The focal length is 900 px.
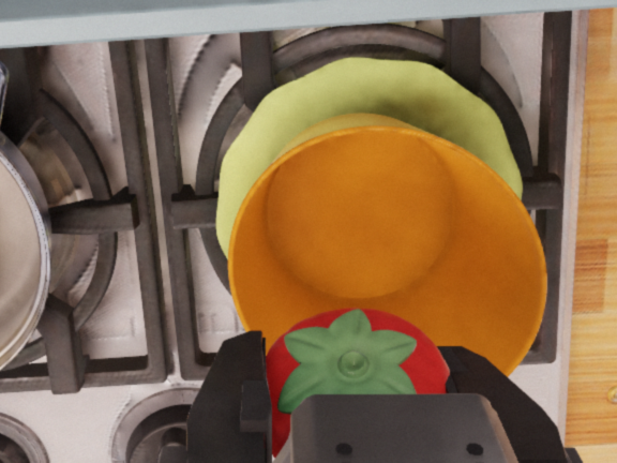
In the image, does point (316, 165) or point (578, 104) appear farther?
point (578, 104)

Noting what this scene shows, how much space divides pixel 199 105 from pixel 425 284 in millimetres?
95

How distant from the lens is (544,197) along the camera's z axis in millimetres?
299

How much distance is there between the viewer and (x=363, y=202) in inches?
11.21

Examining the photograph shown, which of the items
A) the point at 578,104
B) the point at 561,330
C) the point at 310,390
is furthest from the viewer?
the point at 561,330

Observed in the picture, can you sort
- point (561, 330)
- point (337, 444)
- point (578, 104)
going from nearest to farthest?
1. point (337, 444)
2. point (578, 104)
3. point (561, 330)

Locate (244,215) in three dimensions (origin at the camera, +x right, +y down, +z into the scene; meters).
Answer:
(-0.017, -0.004, 0.247)

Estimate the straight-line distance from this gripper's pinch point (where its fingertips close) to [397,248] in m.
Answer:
0.099

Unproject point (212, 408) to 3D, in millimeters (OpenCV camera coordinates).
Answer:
(-17, 32, 162)

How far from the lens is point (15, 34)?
0.145 meters

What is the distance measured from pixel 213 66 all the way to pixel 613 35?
137mm

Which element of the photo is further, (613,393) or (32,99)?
(613,393)

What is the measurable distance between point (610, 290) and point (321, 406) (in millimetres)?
250

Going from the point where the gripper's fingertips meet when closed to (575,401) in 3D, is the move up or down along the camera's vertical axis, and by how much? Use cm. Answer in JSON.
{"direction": "down", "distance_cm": 3.2}

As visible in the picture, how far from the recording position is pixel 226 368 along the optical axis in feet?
0.576

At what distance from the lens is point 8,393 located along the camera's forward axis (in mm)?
336

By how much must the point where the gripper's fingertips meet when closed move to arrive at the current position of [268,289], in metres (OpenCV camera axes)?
(-0.021, -0.017, 0.076)

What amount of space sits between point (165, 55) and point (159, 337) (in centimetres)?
10.0

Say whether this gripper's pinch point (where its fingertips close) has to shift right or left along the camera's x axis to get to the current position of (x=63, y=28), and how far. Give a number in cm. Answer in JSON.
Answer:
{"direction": "left", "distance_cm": 4.9}

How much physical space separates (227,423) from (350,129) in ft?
0.313

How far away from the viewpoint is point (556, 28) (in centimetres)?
28.9

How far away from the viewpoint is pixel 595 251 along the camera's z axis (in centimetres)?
34.0

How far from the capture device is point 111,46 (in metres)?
0.284

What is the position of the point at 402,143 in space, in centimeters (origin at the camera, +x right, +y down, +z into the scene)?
(2.9, -2.7, 27.9)

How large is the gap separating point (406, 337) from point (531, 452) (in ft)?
0.120

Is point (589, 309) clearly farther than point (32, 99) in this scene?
Yes

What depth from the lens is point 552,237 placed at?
313 millimetres
